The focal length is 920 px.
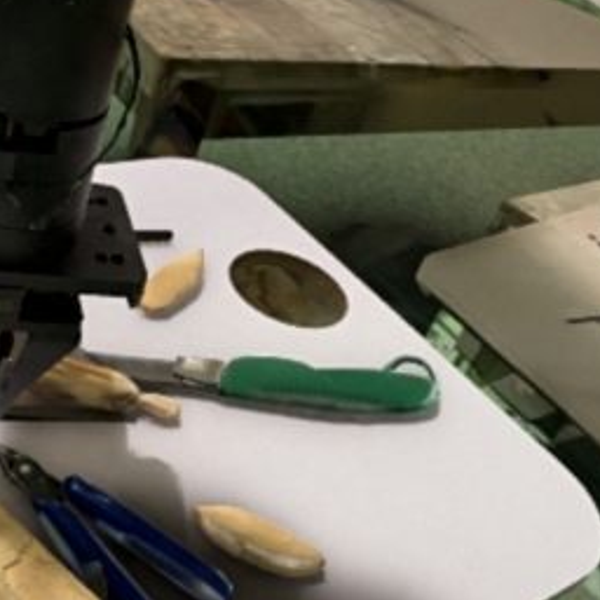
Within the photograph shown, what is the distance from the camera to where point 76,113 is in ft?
0.96

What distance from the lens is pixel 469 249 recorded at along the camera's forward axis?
0.77m

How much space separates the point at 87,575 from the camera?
360mm

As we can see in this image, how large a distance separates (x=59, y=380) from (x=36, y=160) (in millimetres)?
165

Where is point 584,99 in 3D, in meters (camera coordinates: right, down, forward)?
(0.314, -0.220, 1.086)

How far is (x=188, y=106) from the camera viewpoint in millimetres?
721

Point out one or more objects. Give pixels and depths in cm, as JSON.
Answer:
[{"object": "green utility knife", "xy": [385, 397], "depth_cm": 51.2}, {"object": "pointed wooden carving", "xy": [291, 561], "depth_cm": 40.0}]

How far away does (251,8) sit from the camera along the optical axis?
33.02 inches

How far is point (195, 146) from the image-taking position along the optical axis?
2.484ft

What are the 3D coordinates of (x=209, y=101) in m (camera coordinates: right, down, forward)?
(-0.073, -0.154, 0.736)

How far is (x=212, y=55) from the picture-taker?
726mm

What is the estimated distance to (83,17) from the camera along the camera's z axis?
0.27m
